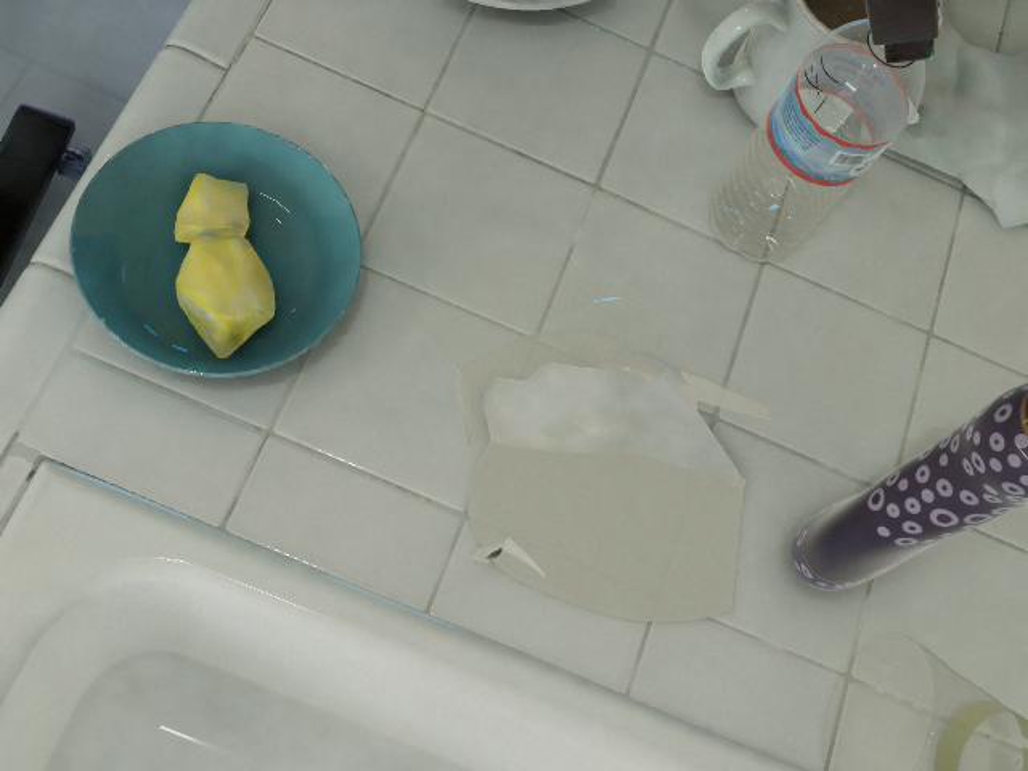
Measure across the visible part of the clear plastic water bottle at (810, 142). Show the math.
Actual span ≈ 6.0 cm
Edge pixels: (767, 112), (859, 177)
Span in the image = √((859 − 767)² + (177 − 112)²) = 113 px
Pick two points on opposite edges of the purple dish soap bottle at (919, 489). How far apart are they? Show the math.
Actual span ≈ 4.1 cm
Edge pixels: (903, 464), (951, 538)
Span in the image = √((951 − 903)² + (538 − 464)²) = 88 px
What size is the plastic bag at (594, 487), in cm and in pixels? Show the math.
Actual span ≈ 15.2 cm
Edge pixels: (472, 475), (741, 503)
Span in the image = √((741 − 472)² + (503 − 475)²) = 270 px
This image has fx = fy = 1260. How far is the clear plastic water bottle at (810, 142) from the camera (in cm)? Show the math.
Distance from the camera = focal length × actual span / span in the image = 1260 × 6.0 / 113 = 66.9 cm
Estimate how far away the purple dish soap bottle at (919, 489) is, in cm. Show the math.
Distance from the camera = focal length × actual span / span in the image = 1260 × 4.1 / 88 = 58.7 cm
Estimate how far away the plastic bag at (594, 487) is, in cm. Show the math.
Distance from the camera = focal length × actual span / span in the image = 1260 × 15.2 / 270 = 70.9 cm
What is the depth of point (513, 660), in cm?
63.6
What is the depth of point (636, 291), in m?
0.736
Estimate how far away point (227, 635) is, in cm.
68.0
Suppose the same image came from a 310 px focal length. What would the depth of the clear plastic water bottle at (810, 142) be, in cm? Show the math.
Distance from the camera = focal length × actual span / span in the image = 310 × 6.0 / 113 = 16.5 cm
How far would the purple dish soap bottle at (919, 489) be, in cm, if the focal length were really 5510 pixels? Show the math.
Distance from the camera = focal length × actual span / span in the image = 5510 × 4.1 / 88 = 256.7 cm
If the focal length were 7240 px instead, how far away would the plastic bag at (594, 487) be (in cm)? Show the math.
Distance from the camera = focal length × actual span / span in the image = 7240 × 15.2 / 270 = 407.6 cm
